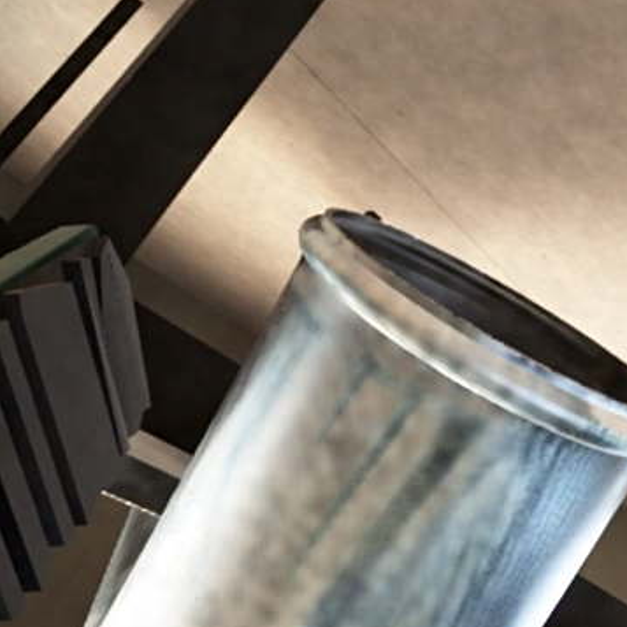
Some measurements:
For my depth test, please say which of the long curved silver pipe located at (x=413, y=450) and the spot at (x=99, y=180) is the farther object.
the spot at (x=99, y=180)
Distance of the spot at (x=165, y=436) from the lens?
36.7 centimetres
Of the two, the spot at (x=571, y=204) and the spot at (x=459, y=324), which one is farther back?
the spot at (x=571, y=204)
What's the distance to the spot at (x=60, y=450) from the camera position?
6.9 centimetres
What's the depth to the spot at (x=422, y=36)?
141.7 centimetres
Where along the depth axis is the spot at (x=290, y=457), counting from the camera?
13.7 centimetres
